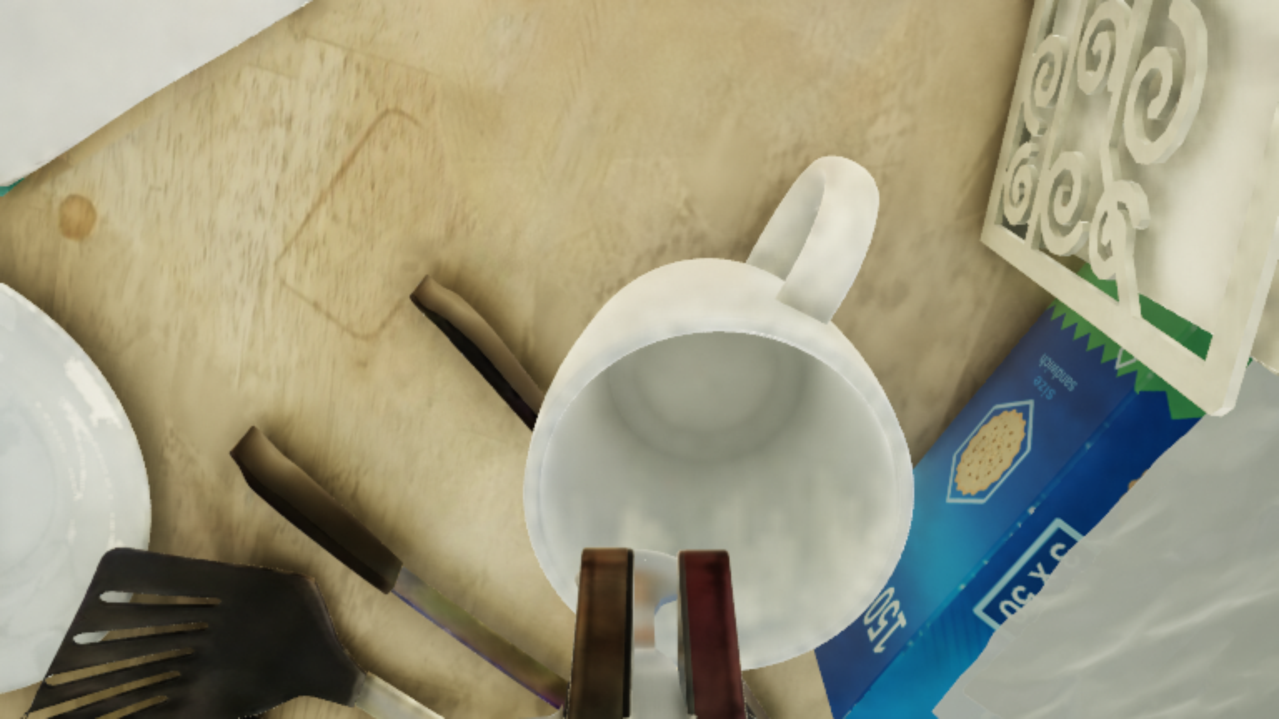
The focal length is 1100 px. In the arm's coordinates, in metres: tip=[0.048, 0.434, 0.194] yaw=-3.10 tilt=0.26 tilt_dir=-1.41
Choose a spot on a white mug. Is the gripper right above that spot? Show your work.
White mug: at (756, 386)
Where the gripper would land: (663, 295)
Error right in the image ≈ 0.031 m
Error up in the image ≈ -0.047 m
Image right, in the arm's axes = (cos(yaw), sin(yaw)) = (cos(-3.10), sin(-3.10)) = (-0.999, -0.042)
Image up, in the arm's axes = (-sin(yaw), cos(yaw)) = (0.042, -0.999)
Move = error right × image right + error up × image up = 0.031 × (-0.999, -0.042) + (-0.047) × (0.042, -0.999) = (-0.033, 0.046) m
Goal = tip + move = (0.048, 0.434) + (-0.033, 0.046) = (0.015, 0.480) m
Distance to move = √((-0.033)² + 0.046²) = 0.057 m
Lined up (within 0.02 m)? 0.057 ≥ 0.02, so no
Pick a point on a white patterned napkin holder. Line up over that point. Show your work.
White patterned napkin holder: at (1223, 388)
Where the gripper would land: (663, 295)
Error right in the image ≈ 0.107 m
Error up in the image ≈ 0.007 m (measured in the arm's xy plane; from this camera angle, the point appears below the landing spot)
Image right, in the arm's axes = (cos(yaw), sin(yaw)) = (cos(-3.10), sin(-3.10)) = (-0.999, -0.042)
Image up, in the arm's axes = (-sin(yaw), cos(yaw)) = (0.042, -0.999)
Move = error right × image right + error up × image up = 0.107 × (-0.999, -0.042) + 0.007 × (0.042, -0.999) = (-0.107, -0.011) m
Goal = tip + move = (0.048, 0.434) + (-0.107, -0.011) = (-0.059, 0.423) m
Distance to move = √((-0.107)² + (-0.011)²) = 0.108 m
Lined up already (within 0.02 m)? 0.108 ≥ 0.02, so no
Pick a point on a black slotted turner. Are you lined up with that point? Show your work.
Black slotted turner: at (272, 611)
Where the gripper would land: (663, 295)
Error right in the image ≈ -0.141 m
Error up in the image ≈ -0.134 m
Image right, in the arm's axes = (cos(yaw), sin(yaw)) = (cos(-3.10), sin(-3.10)) = (-0.999, -0.042)
Image up, in the arm's axes = (-sin(yaw), cos(yaw)) = (0.042, -0.999)
Move = error right × image right + error up × image up = -0.141 × (-0.999, -0.042) + (-0.134) × (0.042, -0.999) = (0.135, 0.140) m
Goal = tip + move = (0.048, 0.434) + (0.135, 0.140) = (0.183, 0.574) m
Distance to move = √(0.135² + 0.140²) = 0.194 m
Lined up (within 0.02 m)? 0.194 ≥ 0.02, so no
